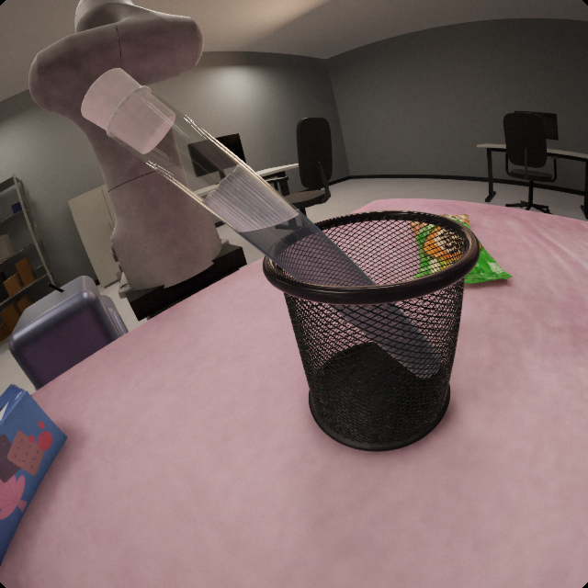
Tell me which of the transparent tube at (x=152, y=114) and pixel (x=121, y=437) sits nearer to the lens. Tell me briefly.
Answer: The transparent tube at (x=152, y=114), by the look of it.
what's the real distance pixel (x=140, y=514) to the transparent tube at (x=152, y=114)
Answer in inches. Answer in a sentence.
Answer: It comes to 7.1 inches.
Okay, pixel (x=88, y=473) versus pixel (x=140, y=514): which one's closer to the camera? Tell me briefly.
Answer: Should be pixel (x=140, y=514).
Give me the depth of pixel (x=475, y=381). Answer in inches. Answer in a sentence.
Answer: Pixel (x=475, y=381) sits about 5.6 inches away.
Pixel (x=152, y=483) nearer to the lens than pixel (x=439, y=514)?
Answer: No.
